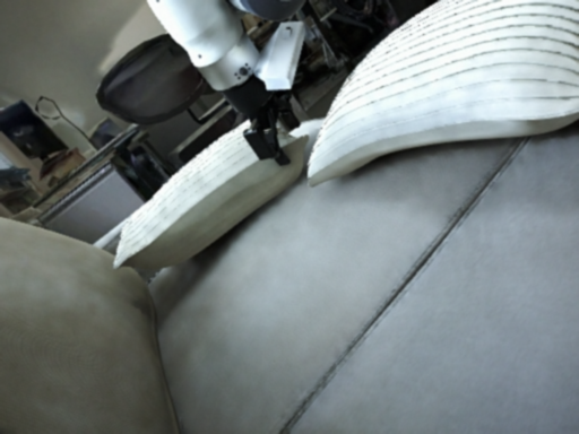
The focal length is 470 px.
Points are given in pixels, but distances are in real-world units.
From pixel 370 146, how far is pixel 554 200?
9.12 inches

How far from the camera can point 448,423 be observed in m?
0.291

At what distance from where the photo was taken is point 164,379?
0.616 metres

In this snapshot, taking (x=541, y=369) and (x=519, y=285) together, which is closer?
(x=541, y=369)

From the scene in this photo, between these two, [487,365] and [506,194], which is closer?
[487,365]

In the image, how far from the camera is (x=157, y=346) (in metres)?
0.719

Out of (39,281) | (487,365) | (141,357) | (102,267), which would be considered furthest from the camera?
(102,267)

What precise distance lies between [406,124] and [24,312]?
448 mm

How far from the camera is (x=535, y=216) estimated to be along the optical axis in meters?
0.364

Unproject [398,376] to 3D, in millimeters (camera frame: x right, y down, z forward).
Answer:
(82, 121, 350)

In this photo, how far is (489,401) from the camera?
0.280m

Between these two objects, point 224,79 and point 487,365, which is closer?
point 487,365

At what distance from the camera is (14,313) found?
1.589 ft

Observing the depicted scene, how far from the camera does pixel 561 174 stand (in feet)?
1.237

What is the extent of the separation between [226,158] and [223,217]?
103 millimetres

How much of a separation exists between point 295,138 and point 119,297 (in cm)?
39.7

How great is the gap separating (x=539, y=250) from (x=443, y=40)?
20.9 cm

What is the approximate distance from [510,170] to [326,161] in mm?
243

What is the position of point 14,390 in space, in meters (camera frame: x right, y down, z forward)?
(-0.226, 0.143, 0.382)

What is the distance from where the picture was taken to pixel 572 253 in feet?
1.020

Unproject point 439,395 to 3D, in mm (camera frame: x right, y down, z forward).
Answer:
(100, 119, 310)

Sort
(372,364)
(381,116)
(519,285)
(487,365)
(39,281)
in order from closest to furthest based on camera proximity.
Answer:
(487,365) < (519,285) < (372,364) < (381,116) < (39,281)

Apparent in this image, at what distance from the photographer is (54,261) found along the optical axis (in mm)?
781
